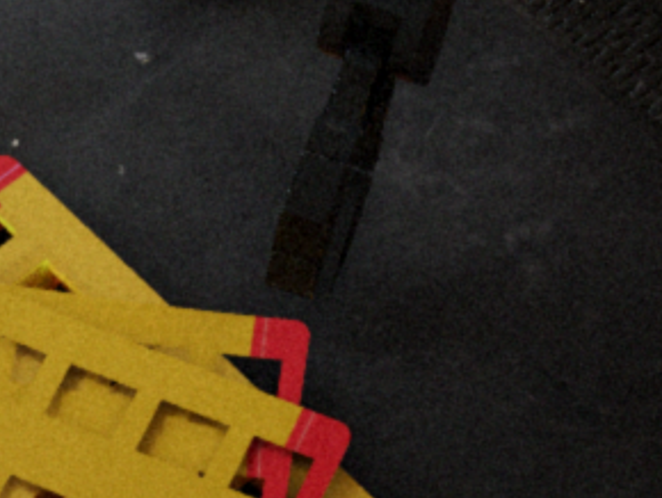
Q1. camera to the surface at x=144, y=304 distance pls
[a] 5.36 m
[b] 2.21 m
[c] 3.44 m
A1. b

Q2. How distant is the yellow cardboard sheet at x=181, y=334 from the surface at x=39, y=142?
[a] 0.17 m
[b] 0.35 m
A2. a

Q3. i need the depth for the yellow cardboard sheet at x=181, y=334
[a] 4.71 m
[b] 2.20 m
A3. b

Q4. How far are the surface at x=117, y=12 and the surface at x=478, y=190 from each other?
[a] 0.24 m
[b] 0.49 m
A4. a

Q5. What's the range from the camera to the surface at x=5, y=183?
[a] 3.21 m
[b] 4.58 m
[c] 2.25 m
[d] 6.53 m
A5. c

Q6. Checking: how far is the surface at x=117, y=12 from my camera right now?
[a] 1.19 m
[b] 2.35 m
A6. b

Q7. Taking 1.6 m as the threshold, is the surface at x=478, y=190 beyond it from the camera?
[a] No
[b] Yes
A7. b

Q8. Estimate how far from the lens the surface at x=44, y=220 is.
[a] 1.23 m
[b] 2.24 m
A8. b

